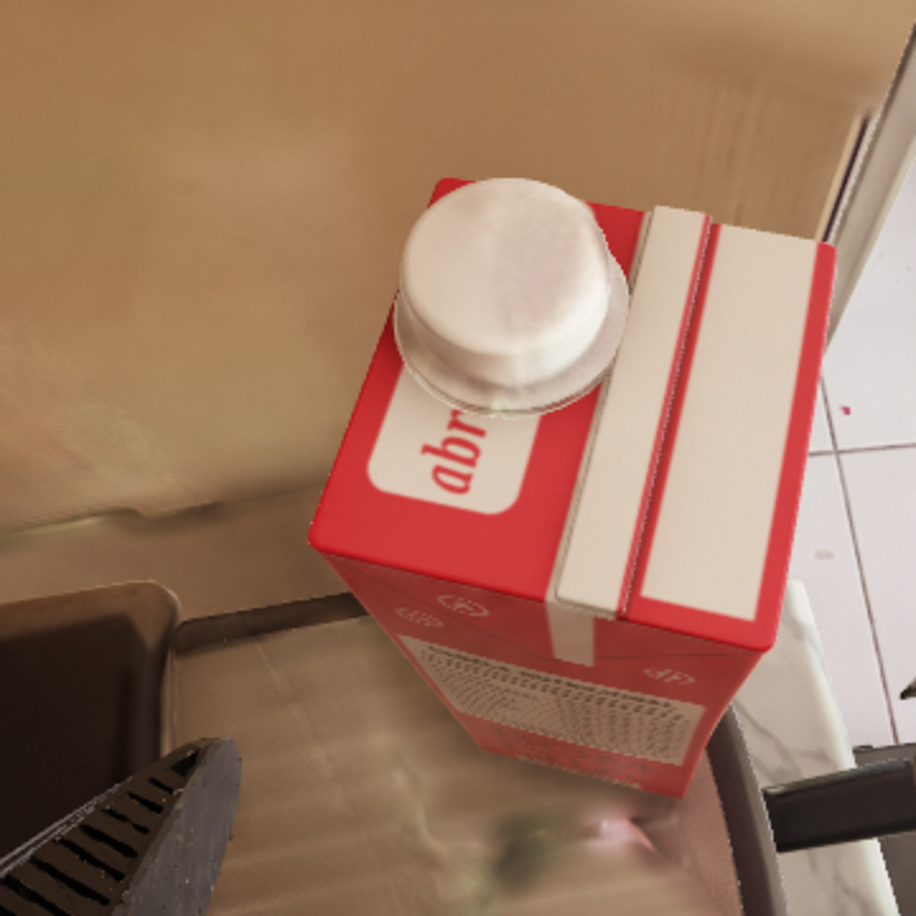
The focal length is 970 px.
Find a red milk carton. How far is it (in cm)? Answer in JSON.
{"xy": [609, 599], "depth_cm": 13.3}
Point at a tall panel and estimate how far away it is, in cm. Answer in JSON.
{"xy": [909, 128], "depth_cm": 26.8}
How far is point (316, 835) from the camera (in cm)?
31.0
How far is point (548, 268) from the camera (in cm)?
14.0
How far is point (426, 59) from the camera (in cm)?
21.3
